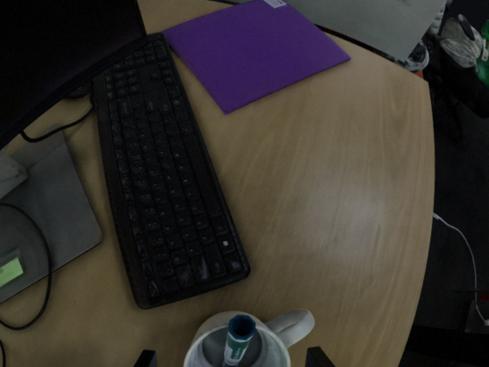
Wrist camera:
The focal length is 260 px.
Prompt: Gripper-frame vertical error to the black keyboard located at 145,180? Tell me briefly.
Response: A correction of 13.1 centimetres up.

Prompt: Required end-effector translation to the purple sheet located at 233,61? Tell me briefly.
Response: Roughly 1.9 centimetres right, 34.7 centimetres up and 24.4 centimetres forward.

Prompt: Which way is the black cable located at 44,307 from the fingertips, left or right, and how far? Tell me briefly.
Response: Just about 24.0 centimetres left.

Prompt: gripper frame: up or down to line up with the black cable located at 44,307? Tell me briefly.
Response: It's down.

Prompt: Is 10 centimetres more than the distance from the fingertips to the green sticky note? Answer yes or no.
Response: no

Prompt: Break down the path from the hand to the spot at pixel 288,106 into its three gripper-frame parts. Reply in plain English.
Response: 10.3 centimetres right, 25.5 centimetres up and 22.8 centimetres forward in the gripper frame.

